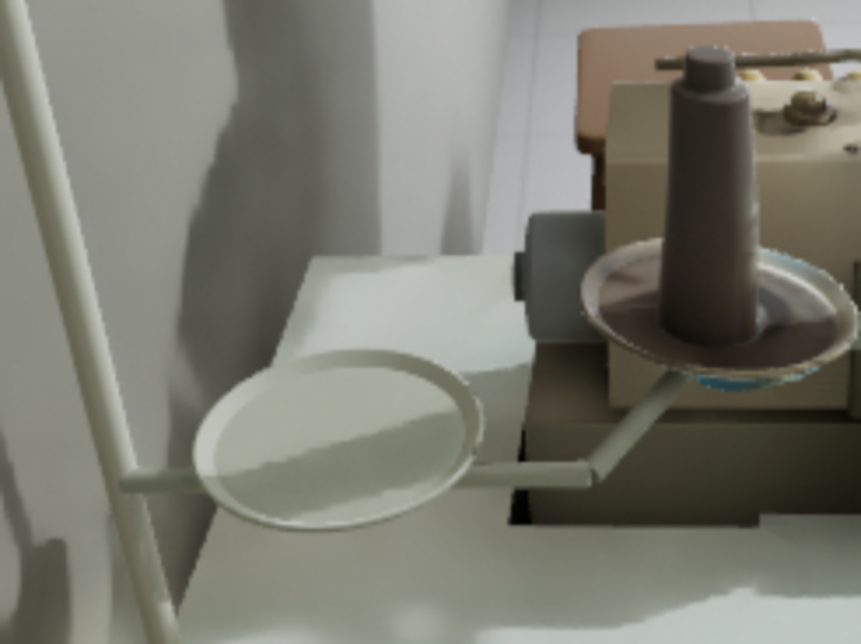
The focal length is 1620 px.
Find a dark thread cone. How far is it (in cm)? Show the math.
Pixel: (708, 201)
Edge pixels: (710, 45), (710, 345)
Size in pixels = 345 - 45 = 300 px
Actual size: about 12.1 cm
Depth = focal length * actual size / size in pixels = 1620 * 12.1 / 300 = 65.3 cm
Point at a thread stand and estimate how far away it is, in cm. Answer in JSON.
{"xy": [379, 449], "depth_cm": 64.1}
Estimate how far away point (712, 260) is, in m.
0.63
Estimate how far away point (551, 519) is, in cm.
88.8
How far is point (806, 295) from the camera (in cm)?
69.4
